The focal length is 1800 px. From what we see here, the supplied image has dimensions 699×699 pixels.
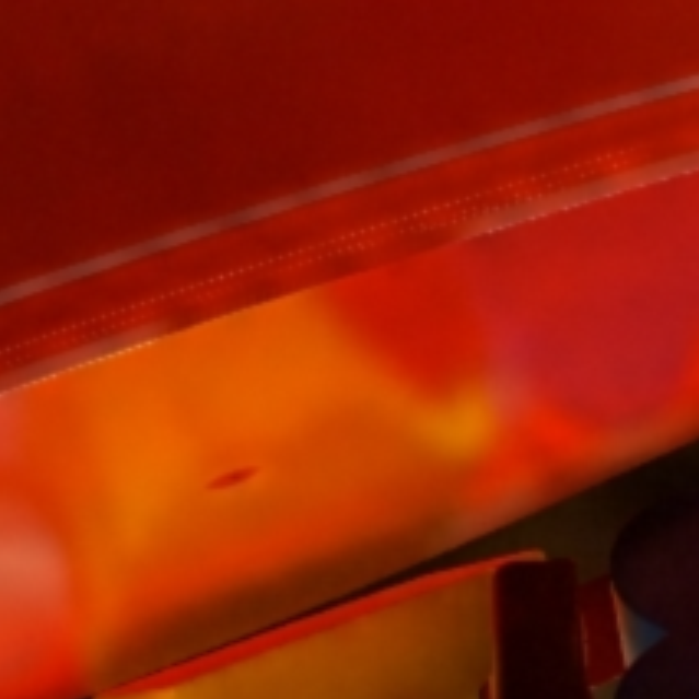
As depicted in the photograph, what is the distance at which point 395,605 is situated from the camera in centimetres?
17.5

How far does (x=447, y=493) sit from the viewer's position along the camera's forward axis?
169 mm

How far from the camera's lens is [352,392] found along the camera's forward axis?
124 millimetres

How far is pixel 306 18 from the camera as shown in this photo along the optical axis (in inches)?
1.87

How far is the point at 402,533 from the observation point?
0.179m

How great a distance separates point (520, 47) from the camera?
0.046 meters

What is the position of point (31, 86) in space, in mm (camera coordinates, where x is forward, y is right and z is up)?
(47, -8, 7)

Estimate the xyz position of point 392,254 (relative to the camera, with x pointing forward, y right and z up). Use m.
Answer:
(0.043, 0.001, 0.002)

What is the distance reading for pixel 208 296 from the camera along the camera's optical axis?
4.1 centimetres

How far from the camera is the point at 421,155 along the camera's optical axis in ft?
0.140

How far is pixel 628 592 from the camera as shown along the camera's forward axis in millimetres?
180
